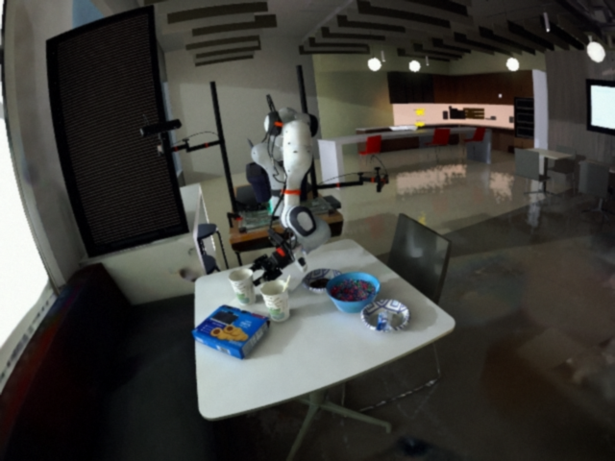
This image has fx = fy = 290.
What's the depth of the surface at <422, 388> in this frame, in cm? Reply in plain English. From where the picture was taken, the surface at <422, 388> is about 133.1 cm away.
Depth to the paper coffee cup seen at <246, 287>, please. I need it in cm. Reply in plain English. Relative to the camera, the paper coffee cup seen at <246, 287> sits at a depth of 97.4 cm.
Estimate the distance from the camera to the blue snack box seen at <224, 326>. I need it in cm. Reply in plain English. The estimated depth of the blue snack box seen at <224, 326> from the camera is 85.2 cm.
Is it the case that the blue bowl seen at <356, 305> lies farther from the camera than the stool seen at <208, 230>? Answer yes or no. no
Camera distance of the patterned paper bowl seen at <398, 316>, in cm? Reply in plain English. The distance between the camera and the patterned paper bowl seen at <398, 316> comes out to 85.1 cm.
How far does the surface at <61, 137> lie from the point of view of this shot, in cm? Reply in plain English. The distance between the lens and the surface at <61, 137> is 113.1 cm.
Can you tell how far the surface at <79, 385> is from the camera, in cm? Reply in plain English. The surface at <79, 385> appears at a camera distance of 75.9 cm.
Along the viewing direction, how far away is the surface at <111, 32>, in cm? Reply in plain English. Measured from the camera, the surface at <111, 32> is 105.8 cm away.
